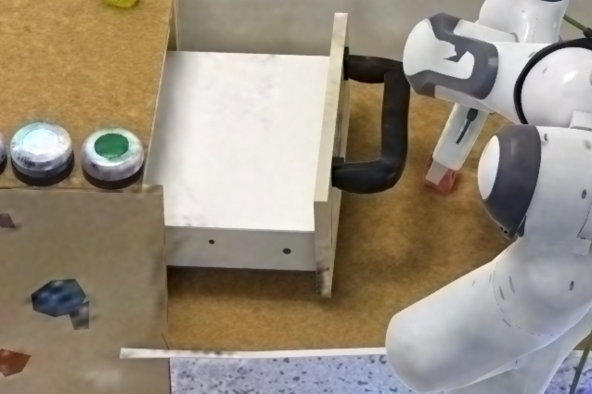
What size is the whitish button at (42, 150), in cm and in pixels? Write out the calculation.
True span: about 7.6 cm
Endpoints: (42, 122), (42, 186)
Span in pixels = 186 - 122 = 64 px
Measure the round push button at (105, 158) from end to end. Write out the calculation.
True span: about 7.1 cm
Endpoints: (81, 158), (144, 158)
Span in pixels = 144 - 81 = 63 px
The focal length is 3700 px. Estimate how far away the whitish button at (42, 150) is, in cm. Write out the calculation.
Distance = focal length * true span / span in pixels = 3700 * 7.6 / 64 = 439.4 cm
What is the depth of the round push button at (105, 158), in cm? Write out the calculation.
Distance = focal length * true span / span in pixels = 3700 * 7.1 / 63 = 417.0 cm
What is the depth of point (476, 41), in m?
4.071
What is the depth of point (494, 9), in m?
4.265
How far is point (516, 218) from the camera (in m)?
3.832
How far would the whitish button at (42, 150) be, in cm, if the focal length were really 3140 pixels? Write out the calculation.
Distance = focal length * true span / span in pixels = 3140 * 7.6 / 64 = 372.9 cm
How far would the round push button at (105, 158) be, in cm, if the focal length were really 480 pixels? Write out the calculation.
Distance = focal length * true span / span in pixels = 480 * 7.1 / 63 = 54.1 cm
